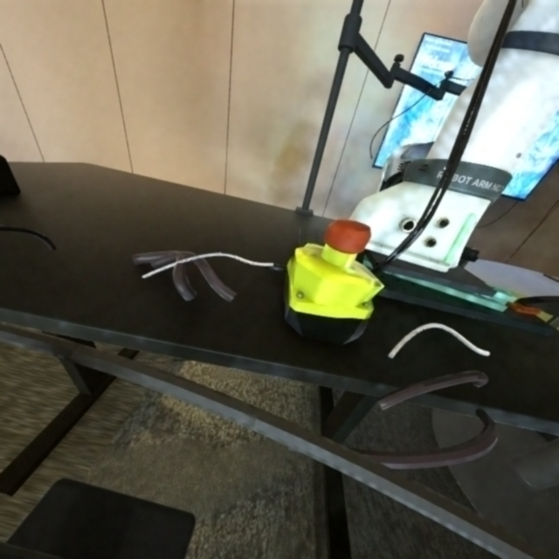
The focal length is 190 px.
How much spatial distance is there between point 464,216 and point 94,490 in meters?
0.43

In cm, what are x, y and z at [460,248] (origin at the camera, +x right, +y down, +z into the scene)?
(28.2, -4.8, 30.3)

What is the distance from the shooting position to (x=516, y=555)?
29 millimetres

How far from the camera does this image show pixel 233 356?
156mm

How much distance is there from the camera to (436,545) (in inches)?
25.33

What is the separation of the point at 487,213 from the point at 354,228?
232.7 cm

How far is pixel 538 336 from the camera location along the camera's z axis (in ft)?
0.90

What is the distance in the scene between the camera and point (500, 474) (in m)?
0.83

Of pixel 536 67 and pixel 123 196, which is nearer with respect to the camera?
pixel 536 67

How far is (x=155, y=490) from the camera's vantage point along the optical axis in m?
0.62

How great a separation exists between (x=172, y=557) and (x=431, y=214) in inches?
12.66

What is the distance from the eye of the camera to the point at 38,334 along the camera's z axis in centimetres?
4.6

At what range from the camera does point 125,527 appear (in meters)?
0.07

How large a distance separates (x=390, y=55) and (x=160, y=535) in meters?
2.10

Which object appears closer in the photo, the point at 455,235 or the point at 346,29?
the point at 455,235

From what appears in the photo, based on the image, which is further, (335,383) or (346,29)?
(346,29)

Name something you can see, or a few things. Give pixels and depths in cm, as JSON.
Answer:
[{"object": "stop button", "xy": [342, 309], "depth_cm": 16.1}]

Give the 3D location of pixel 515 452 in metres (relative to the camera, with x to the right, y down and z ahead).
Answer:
(1.122, 0.819, 0.925)
